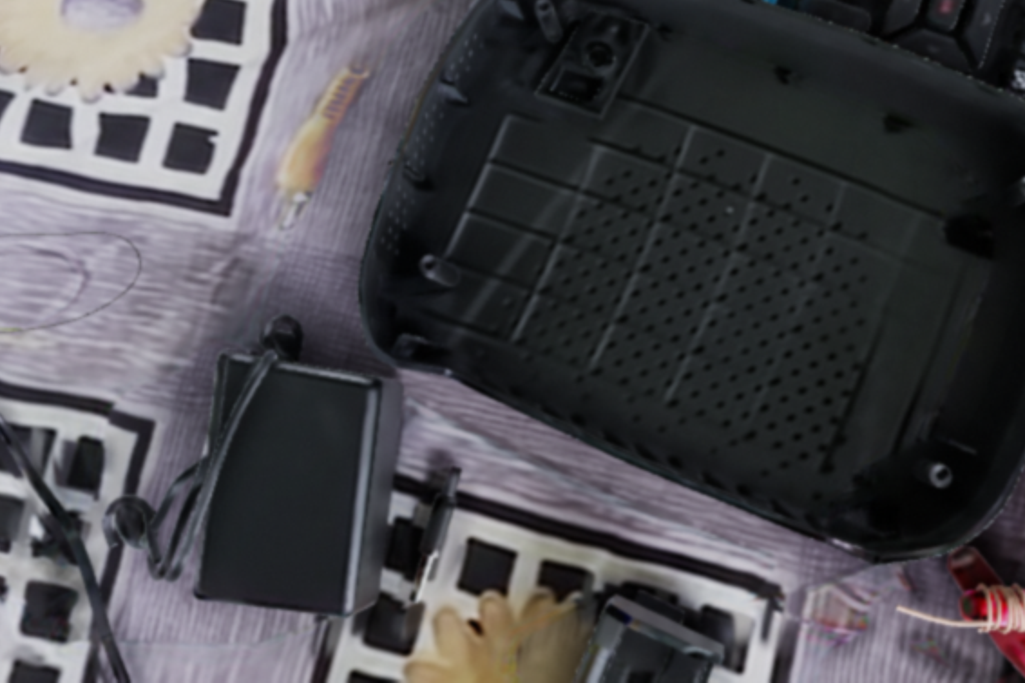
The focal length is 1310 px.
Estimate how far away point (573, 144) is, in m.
0.381
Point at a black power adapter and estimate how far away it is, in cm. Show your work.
Position in the image: (312, 488)
Endpoints: (212, 601), (351, 373)
Size in pixels = √((351 - 212)² + (601 - 373)²) = 267 px
True size ≈ 6.8 cm
Depth = focal length × true size / size in pixels = 1310 × 6.8 / 267 = 33.4 cm
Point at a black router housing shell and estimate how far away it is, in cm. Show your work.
Position in the image: (645, 279)
Endpoints: (643, 469), (827, 21)
Size in pixels = √((827 - 643)² + (469 - 21)²) = 484 px
True size ≈ 13.3 cm
Depth = focal length × true size / size in pixels = 1310 × 13.3 / 484 = 36.0 cm
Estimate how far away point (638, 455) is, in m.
0.357
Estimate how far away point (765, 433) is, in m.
0.360
